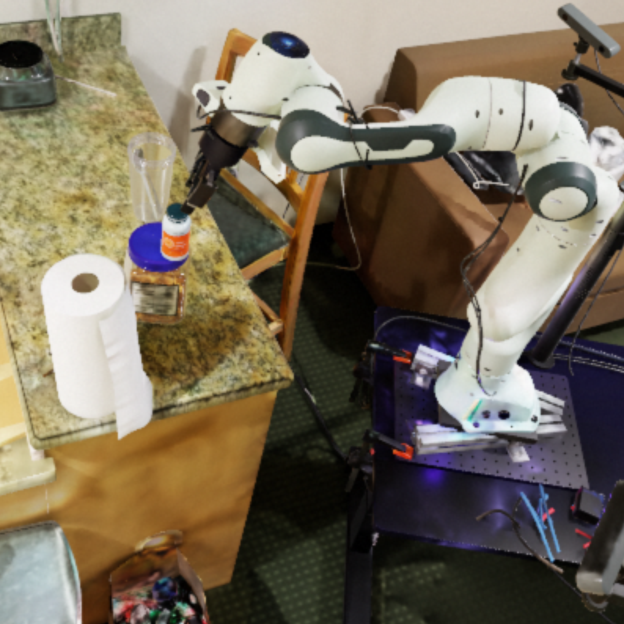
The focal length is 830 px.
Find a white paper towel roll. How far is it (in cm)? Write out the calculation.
Position in the image: (85, 319)
Edge pixels: (52, 357), (138, 337)
Span in the image = √((138 - 52)² + (357 - 337)²) = 88 px
True span ≈ 14.6 cm
Distance from the camera = focal length × true span / span in the image = 830 × 14.6 / 88 = 137.7 cm
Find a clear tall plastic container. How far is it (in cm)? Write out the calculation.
Position in the image: (151, 172)
Edge pixels: (130, 177), (170, 177)
Span in the image = 170 - 130 = 40 px
True span ≈ 8.5 cm
Distance from the camera = focal length × true span / span in the image = 830 × 8.5 / 40 = 176.4 cm
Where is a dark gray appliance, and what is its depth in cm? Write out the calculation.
Position in the image: (27, 69)
Edge pixels: (16, 39), (23, 109)
Span in the image = √((23 - 16)² + (109 - 39)²) = 70 px
True span ≈ 18.2 cm
Distance from the camera = focal length × true span / span in the image = 830 × 18.2 / 70 = 215.8 cm
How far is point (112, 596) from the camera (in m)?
2.044
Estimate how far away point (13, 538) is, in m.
1.630
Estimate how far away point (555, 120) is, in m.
1.228
